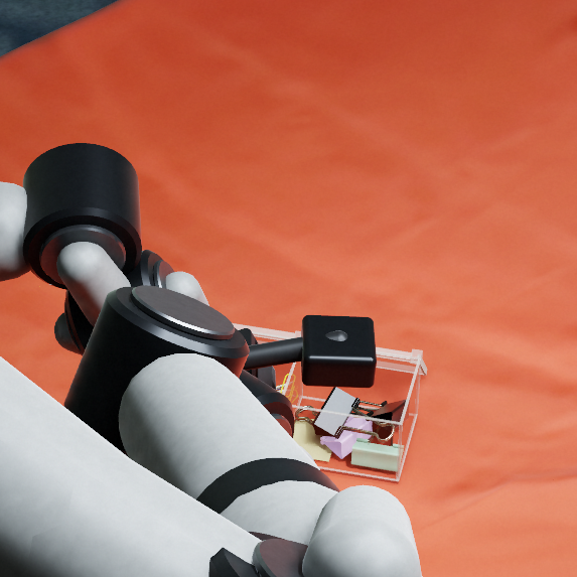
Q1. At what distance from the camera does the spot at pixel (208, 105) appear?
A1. approx. 1.81 m

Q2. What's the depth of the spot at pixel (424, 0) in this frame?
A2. approx. 1.94 m

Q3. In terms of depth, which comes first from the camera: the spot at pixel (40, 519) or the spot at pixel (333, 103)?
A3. the spot at pixel (40, 519)

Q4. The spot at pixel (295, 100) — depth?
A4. approx. 1.81 m

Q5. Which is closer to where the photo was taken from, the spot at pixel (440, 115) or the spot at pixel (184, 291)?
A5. the spot at pixel (184, 291)

